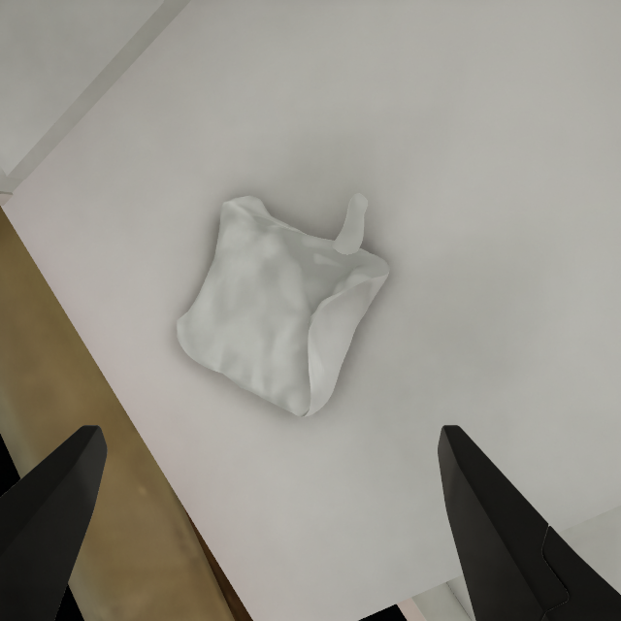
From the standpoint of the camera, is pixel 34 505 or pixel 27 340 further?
pixel 27 340

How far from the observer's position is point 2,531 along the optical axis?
99mm

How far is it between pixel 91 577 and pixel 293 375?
13.81 inches

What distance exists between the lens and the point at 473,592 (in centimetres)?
11.4

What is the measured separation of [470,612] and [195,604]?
0.260m

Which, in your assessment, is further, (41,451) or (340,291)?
(41,451)

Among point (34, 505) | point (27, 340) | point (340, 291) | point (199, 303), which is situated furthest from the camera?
point (27, 340)

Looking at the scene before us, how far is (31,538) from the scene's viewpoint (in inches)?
4.06

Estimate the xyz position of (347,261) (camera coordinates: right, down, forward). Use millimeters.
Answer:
(20, -26, 275)

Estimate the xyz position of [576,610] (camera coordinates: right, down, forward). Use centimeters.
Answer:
(4.3, 4.9, 8.4)

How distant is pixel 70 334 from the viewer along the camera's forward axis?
1.562 ft

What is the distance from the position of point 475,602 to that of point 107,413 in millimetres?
422

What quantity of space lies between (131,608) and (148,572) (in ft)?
0.139

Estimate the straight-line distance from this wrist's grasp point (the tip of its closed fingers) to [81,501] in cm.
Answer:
4.7

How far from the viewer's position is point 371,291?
11.05 inches

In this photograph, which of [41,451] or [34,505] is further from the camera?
[41,451]

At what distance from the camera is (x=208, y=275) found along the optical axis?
30.9cm

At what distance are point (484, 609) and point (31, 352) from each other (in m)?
0.485

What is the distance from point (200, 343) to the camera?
0.314m

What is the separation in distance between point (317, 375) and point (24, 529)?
0.189 m

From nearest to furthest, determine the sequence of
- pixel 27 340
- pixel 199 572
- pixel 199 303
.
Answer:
pixel 199 303, pixel 199 572, pixel 27 340

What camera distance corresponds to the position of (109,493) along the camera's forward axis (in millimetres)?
476

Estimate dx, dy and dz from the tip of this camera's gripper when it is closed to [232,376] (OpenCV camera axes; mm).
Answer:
(-35, 5, 167)

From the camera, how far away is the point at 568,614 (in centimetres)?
8.3

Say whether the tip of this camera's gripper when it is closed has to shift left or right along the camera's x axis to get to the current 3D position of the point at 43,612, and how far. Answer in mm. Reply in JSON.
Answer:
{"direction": "left", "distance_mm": 46}

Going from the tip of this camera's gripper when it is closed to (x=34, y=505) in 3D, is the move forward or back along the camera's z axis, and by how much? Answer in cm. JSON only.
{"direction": "back", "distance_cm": 3.0}

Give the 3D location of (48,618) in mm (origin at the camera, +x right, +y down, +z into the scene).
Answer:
(-56, 66, 111)
